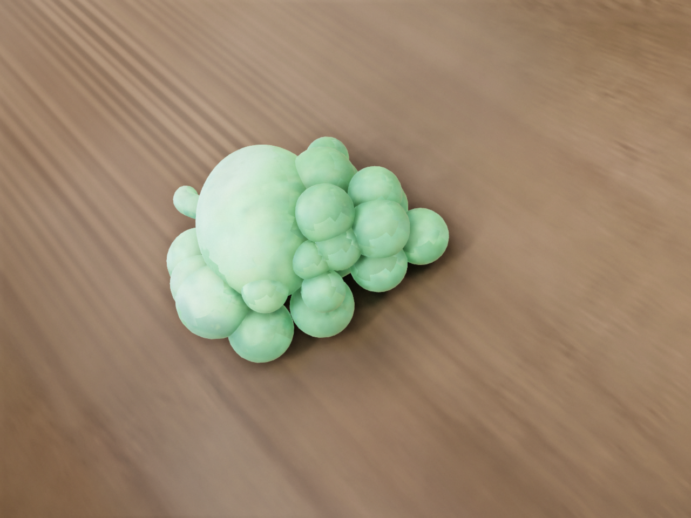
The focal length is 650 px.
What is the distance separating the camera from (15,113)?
0.263 meters

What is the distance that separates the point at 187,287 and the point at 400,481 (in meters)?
0.075

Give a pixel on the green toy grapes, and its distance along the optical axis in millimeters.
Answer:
(305,224), 162 millimeters

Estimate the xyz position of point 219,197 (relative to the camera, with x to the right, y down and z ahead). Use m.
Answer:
(-0.032, -0.016, 0.166)

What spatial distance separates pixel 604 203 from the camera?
17.4 cm

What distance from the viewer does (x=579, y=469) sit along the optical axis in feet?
0.504

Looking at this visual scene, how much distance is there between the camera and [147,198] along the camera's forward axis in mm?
225

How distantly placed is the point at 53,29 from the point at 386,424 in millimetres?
221

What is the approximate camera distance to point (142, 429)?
19.4 centimetres

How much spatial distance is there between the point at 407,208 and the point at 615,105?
6.6 cm

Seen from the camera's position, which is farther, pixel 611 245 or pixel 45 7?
pixel 45 7

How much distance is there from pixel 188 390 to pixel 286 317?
4.1 centimetres

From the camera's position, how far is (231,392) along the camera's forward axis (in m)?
0.189

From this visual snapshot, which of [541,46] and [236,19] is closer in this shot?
[541,46]

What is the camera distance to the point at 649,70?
18.4 cm

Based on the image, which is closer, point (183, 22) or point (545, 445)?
point (545, 445)

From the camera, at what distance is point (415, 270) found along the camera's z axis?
0.184 meters

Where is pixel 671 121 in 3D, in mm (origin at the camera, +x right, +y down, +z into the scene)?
(89, -37, 176)
